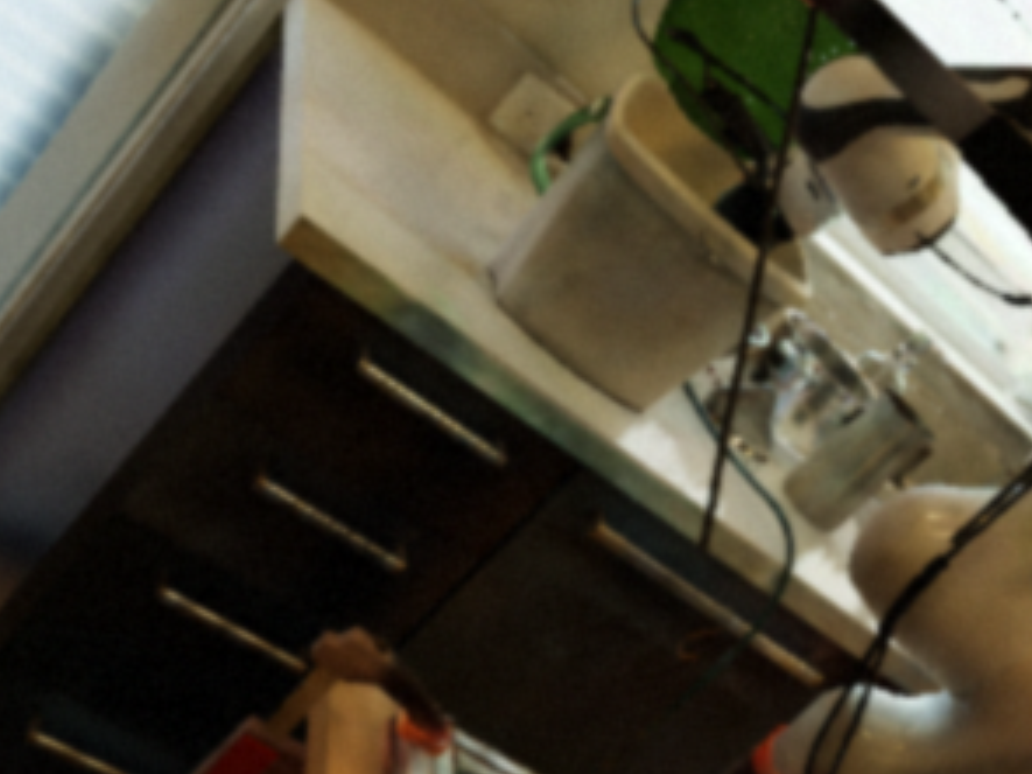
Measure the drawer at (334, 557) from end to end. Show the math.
Actual size ≈ 30.6 cm
Endpoints: (168, 452), (426, 615)
Apparent size = sqrt((426 - 168)^2 + (615 - 452)^2) = 305 px
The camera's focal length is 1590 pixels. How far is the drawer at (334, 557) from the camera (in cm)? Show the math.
Distance from the camera = focal length * actual size / apparent size = 1590 * 30.6 / 305 = 159.5 cm
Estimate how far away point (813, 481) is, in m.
1.77
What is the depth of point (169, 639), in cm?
158.5
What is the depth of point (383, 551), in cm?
152.3
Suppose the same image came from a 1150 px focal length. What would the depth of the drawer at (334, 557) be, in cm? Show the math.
Distance from the camera = focal length * actual size / apparent size = 1150 * 30.6 / 305 = 115.4 cm
